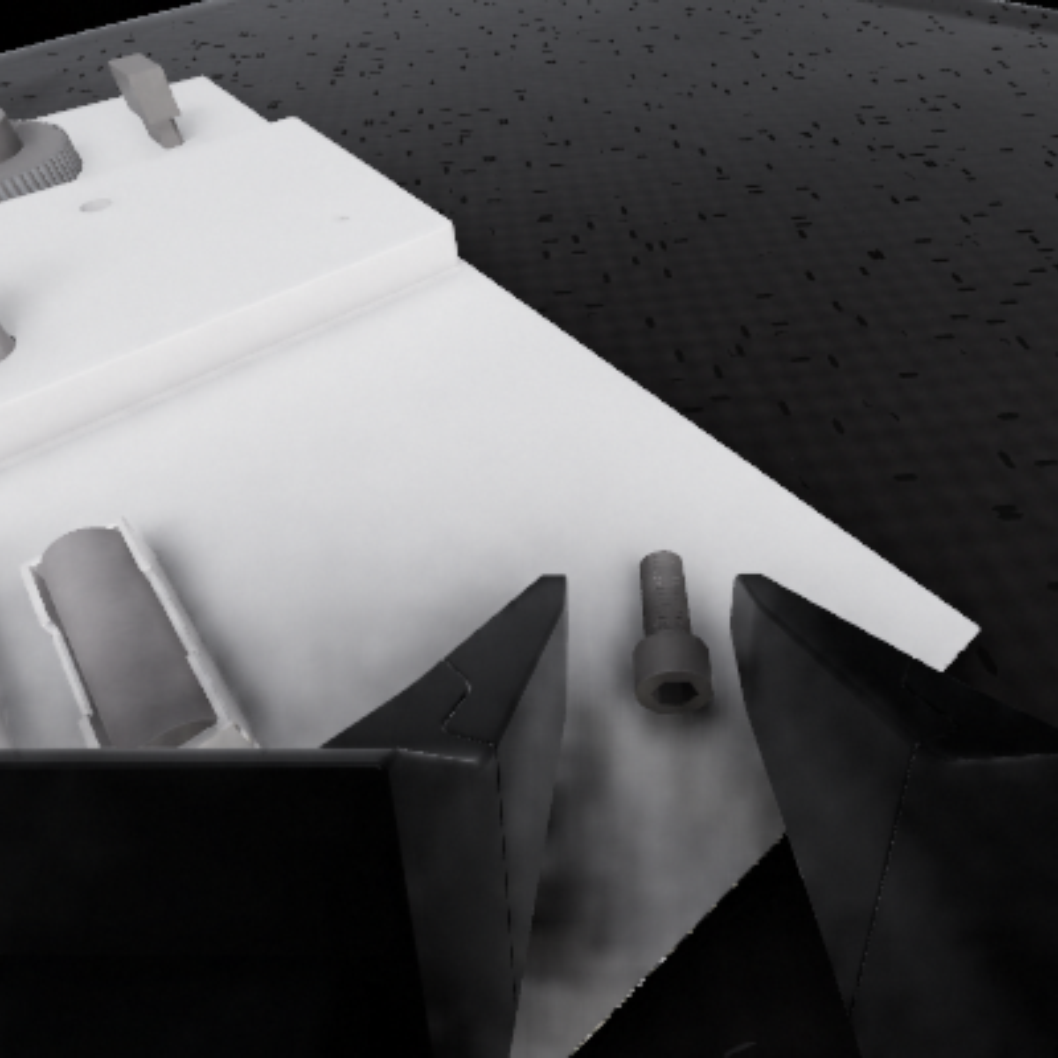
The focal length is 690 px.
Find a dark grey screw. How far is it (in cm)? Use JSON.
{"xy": [681, 686], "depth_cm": 11.6}
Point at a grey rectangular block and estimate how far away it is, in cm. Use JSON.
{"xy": [157, 99], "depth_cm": 25.3}
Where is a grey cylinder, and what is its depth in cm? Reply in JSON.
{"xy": [173, 707], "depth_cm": 10.4}
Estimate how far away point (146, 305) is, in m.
0.174
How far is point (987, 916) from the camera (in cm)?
5.1
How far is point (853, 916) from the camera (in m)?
0.072
